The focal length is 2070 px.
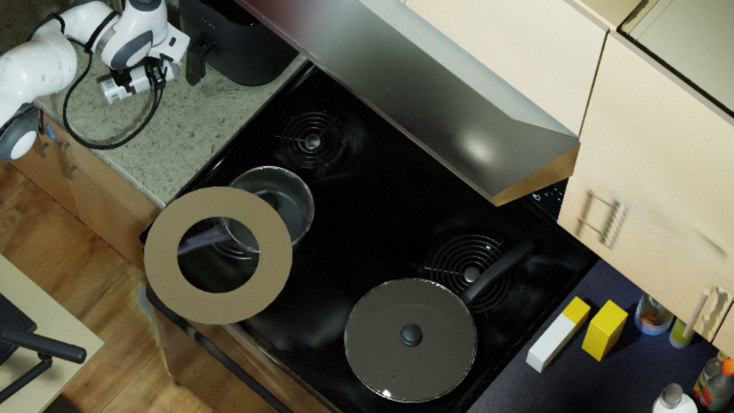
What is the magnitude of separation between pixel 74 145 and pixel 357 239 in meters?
0.764

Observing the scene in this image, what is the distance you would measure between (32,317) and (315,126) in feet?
2.415

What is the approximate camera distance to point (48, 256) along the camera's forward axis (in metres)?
5.440

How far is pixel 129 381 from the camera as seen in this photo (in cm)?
531.2

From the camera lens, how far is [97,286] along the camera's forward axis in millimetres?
5411

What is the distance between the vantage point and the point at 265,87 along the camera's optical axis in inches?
182.36

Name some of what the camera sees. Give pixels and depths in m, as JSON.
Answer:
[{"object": "frying pan", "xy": [504, 262], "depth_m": 4.336}]

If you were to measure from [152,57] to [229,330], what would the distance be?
605 mm

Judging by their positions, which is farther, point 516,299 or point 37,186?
point 37,186

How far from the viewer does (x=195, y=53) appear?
14.731 feet

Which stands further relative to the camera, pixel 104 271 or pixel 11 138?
pixel 104 271

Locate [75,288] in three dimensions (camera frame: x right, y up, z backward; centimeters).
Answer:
(-76.1, -21.3, -540.8)

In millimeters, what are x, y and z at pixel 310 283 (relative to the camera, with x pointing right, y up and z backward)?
(-121, -163, -4400)

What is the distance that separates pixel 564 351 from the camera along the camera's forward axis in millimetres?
4401

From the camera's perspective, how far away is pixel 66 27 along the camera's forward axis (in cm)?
422.3

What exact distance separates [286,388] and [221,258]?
321 millimetres

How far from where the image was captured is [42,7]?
470.0 cm

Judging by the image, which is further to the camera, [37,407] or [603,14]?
[37,407]
